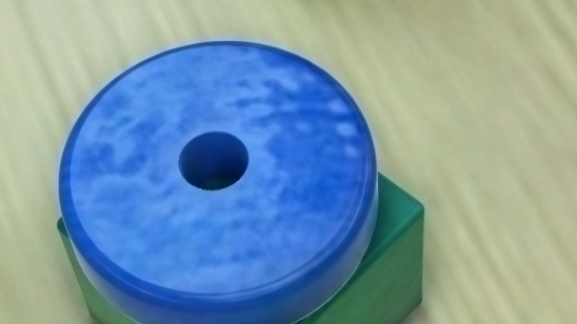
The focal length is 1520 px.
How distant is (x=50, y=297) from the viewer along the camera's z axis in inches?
8.22

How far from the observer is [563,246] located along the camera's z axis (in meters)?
0.21

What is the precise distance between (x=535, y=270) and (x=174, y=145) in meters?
0.06

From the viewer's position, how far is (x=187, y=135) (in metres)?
0.18

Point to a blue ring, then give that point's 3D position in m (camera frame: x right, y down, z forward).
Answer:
(173, 286), at (-0.013, 0.014, 0.168)

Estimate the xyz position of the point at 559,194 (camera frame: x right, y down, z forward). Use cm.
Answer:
(3.8, 0.5, 21.3)

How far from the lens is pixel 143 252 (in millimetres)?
171

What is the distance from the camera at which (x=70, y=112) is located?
0.23 meters

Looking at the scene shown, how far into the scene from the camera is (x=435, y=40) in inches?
9.01

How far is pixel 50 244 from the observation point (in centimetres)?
21.3

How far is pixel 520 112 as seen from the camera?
0.724 feet

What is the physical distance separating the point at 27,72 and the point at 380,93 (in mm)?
54

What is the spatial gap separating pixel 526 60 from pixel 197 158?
0.213 ft

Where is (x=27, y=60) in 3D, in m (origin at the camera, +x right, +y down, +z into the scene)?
(-0.040, -0.015, 0.232)
